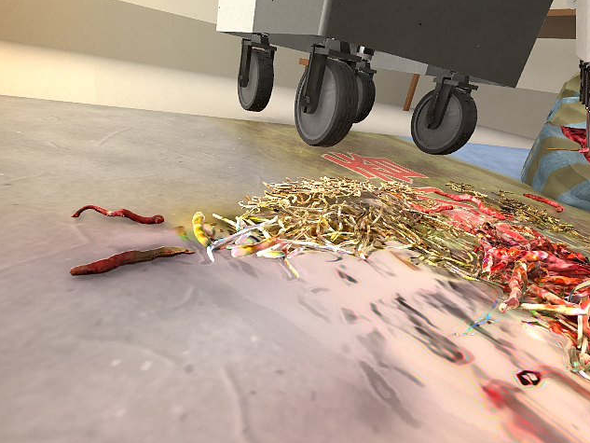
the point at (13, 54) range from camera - 56 inches
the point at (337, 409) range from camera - 7 inches
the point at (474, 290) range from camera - 12 inches
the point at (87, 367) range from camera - 7 inches
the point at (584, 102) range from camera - 17 inches
